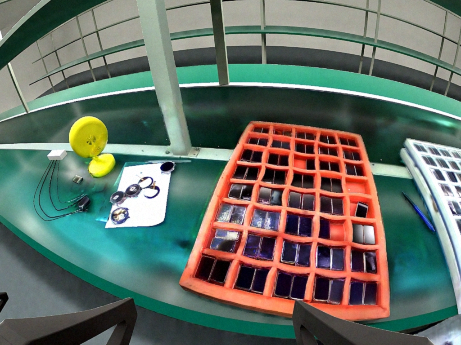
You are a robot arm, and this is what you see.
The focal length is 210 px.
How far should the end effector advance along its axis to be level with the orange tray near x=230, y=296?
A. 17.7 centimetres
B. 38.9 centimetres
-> A.
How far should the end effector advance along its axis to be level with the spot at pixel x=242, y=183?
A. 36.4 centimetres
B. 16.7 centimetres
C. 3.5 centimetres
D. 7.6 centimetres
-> A.
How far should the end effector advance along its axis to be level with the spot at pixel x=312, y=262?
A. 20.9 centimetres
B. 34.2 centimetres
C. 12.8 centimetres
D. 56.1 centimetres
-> A.
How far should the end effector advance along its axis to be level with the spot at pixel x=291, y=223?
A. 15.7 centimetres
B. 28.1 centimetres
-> B.
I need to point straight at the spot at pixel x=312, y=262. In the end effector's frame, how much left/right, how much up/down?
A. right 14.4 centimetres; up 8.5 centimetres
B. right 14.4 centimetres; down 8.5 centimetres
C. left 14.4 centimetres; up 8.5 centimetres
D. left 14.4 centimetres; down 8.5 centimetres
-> B.
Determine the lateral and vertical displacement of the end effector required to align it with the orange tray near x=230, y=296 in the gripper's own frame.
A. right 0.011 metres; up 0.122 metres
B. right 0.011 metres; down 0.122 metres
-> B.
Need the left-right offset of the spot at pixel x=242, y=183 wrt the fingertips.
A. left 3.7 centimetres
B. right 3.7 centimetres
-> B.
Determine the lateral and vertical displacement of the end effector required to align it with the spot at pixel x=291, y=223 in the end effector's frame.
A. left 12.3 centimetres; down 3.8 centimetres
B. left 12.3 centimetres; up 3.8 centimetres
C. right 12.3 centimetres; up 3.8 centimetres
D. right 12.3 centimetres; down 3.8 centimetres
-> D.
